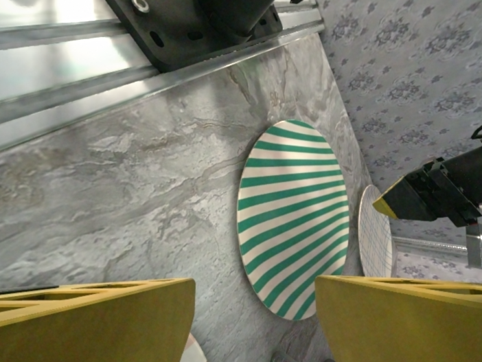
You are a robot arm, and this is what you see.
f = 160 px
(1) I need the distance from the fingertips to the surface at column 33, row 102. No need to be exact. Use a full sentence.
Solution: The distance separating the surface at column 33, row 102 from the fingertips is 6 in.
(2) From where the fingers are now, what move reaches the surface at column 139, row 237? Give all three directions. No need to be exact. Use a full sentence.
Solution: Reaching the surface at column 139, row 237 means the fingers travel 3 in to the left, 0 in up and 2 in forward.
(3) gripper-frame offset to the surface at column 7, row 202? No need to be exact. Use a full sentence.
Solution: Reaching the surface at column 7, row 202 means the fingers travel 4 in to the left, 1 in up and 0 in forward.
